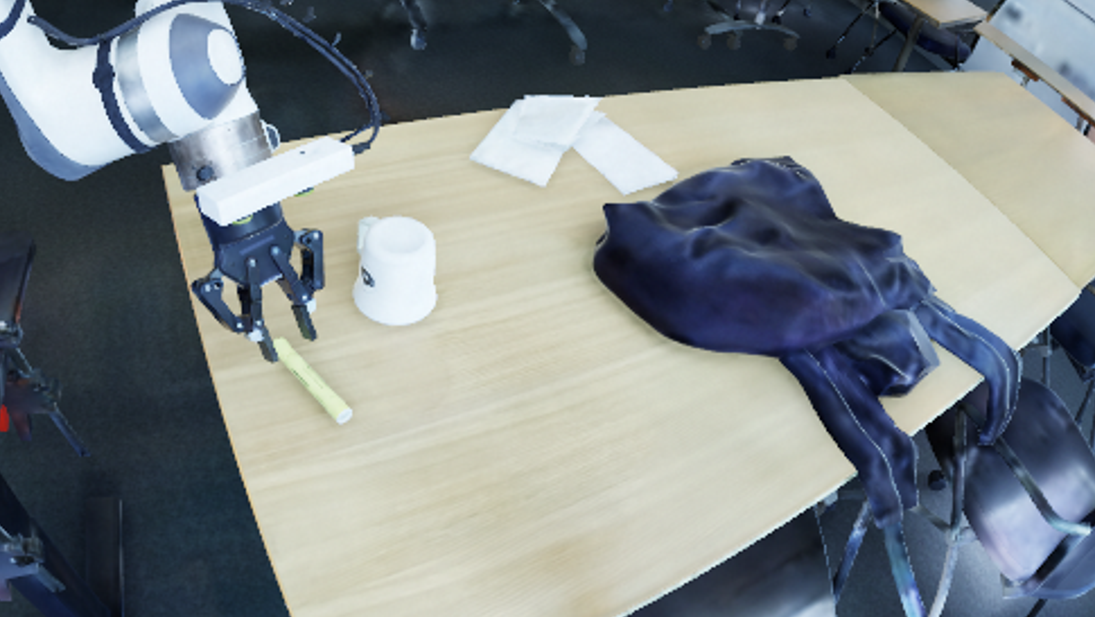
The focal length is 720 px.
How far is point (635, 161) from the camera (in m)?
1.083
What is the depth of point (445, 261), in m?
0.869
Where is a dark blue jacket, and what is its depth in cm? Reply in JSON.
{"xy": [694, 251], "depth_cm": 84.5}
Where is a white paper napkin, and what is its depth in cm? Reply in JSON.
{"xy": [610, 148], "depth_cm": 110.1}
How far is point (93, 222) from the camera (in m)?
1.846
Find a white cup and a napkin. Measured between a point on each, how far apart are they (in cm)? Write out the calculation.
White cup: pixel (396, 249), depth ~ 74.0 cm
Napkin: pixel (509, 150), depth ~ 104.5 cm
Offset across the image ~ 20.4 cm
Depth offset = 104.5 - 74.0 = 30.5 cm
Total distance = sqrt(offset across the image**2 + depth offset**2) = sqrt(20.4**2 + 30.5**2) = 36.7 cm
